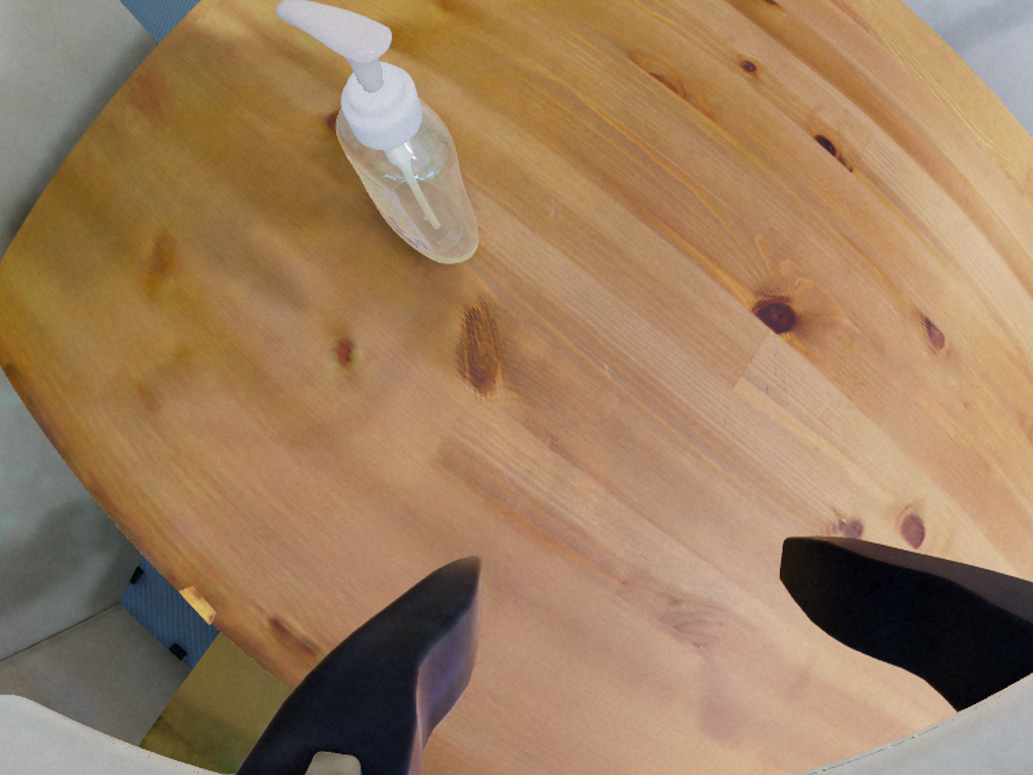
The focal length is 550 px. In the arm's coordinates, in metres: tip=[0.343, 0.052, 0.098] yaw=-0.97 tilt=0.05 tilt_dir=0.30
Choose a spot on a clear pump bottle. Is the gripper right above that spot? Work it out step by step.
Clear pump bottle: pixel (408, 187)
Spot straight below the gripper: (564, 475)
Offset right in the picture ≈ -0.074 m
Offset up in the picture ≈ 0.126 m
Picture right, in the arm's axes = (cos(yaw), sin(yaw)) = (cos(-0.97), sin(-0.97)) = (0.565, -0.825)
Picture up, in the arm's axes = (-sin(yaw), cos(yaw)) = (0.825, 0.565)
Move = offset right × picture right + offset up × picture up = -0.074 × (0.565, -0.825) + 0.126 × (0.825, 0.565) = (0.062, 0.132) m
Goal = tip + move = (0.343, 0.052) + (0.062, 0.132) = (0.405, 0.184) m
Distance to move = √(0.062² + 0.132²) = 0.146 m
Lined up (within 0.02 m)? 0.146 ≥ 0.02, so no
